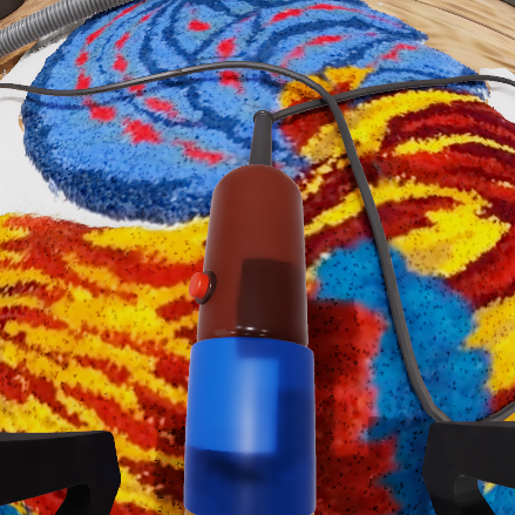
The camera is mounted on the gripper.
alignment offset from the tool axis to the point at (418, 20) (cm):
right: 15.5; up: 30.8
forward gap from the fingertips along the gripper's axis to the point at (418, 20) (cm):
20.7
